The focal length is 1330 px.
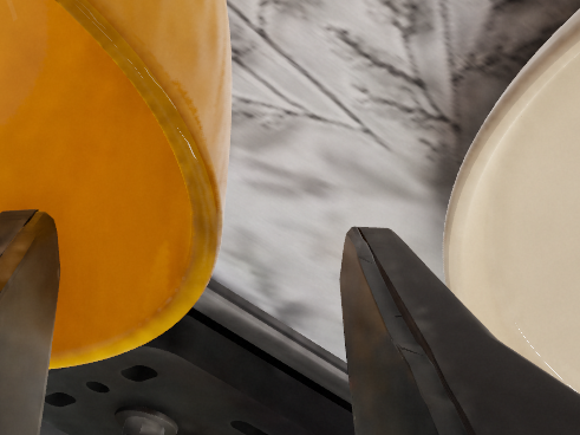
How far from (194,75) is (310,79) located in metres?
0.085

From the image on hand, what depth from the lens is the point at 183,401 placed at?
12.48 inches

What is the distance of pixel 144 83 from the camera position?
11.7 centimetres

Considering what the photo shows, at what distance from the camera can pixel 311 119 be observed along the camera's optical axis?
8.60 inches

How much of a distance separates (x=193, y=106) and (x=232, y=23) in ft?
0.263

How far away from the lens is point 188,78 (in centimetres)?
12.3

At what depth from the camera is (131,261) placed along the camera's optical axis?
16.8 cm

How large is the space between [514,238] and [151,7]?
11.5cm

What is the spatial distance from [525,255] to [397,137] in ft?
0.097

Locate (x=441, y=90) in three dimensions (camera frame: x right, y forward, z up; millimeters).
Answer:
(23, 205, 19)

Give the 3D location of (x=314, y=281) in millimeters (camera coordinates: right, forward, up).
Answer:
(5, 264, -13)

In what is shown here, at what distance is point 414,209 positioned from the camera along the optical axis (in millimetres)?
234

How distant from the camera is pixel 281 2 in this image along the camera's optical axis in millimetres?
195

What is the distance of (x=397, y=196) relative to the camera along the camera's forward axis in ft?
0.762

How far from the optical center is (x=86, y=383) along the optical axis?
12.68 inches

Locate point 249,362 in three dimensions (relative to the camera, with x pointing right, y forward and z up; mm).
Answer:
(-9, 309, -33)
